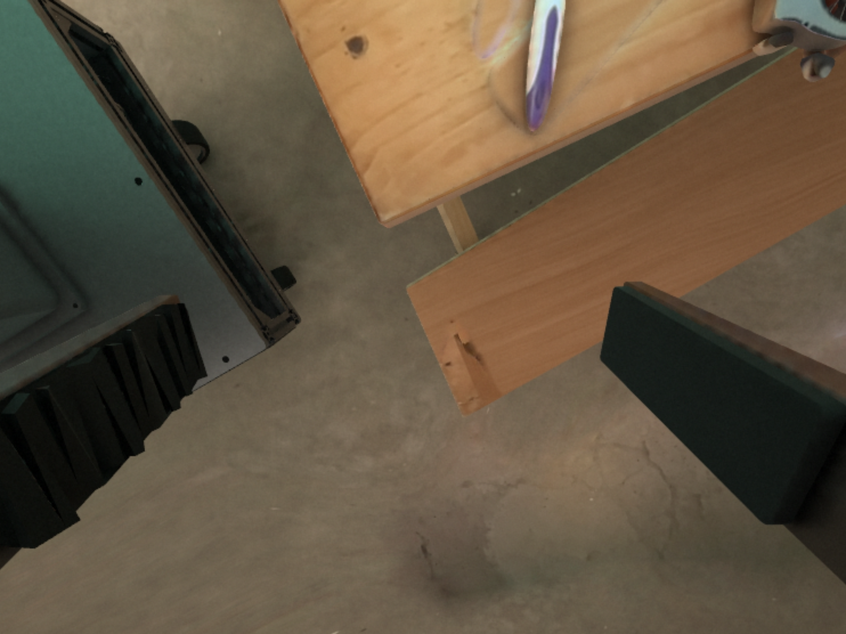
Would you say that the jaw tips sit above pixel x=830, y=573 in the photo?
yes
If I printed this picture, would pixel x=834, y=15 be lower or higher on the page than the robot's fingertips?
higher
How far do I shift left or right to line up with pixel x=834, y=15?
181 millimetres right
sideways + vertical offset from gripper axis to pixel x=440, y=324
48 millimetres right; 173 millimetres down
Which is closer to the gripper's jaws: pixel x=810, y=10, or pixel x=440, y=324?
pixel x=810, y=10
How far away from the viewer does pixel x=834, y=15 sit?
157 millimetres
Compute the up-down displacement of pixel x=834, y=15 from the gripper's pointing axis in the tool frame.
93 millimetres up
